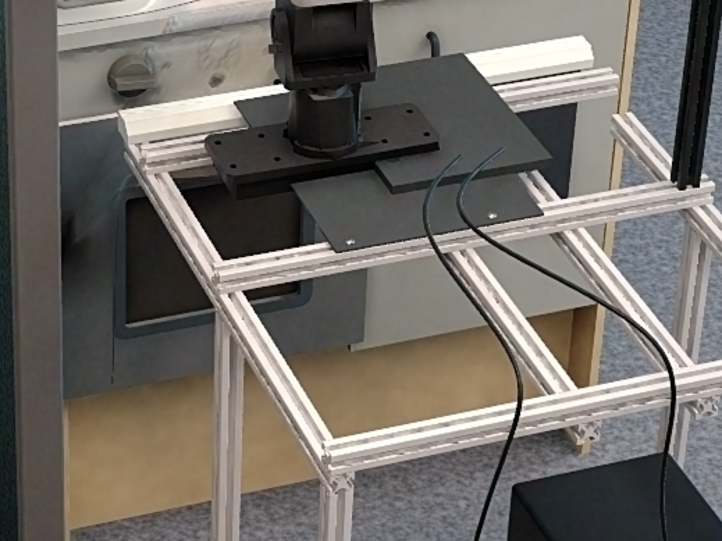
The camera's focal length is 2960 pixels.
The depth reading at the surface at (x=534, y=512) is 8.7 feet.
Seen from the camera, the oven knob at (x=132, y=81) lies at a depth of 9.1 feet.
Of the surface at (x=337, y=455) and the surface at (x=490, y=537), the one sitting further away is the surface at (x=490, y=537).
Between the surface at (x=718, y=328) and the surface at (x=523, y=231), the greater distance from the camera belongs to the surface at (x=718, y=328).
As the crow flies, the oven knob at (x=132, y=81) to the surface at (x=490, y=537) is 2.3 feet.
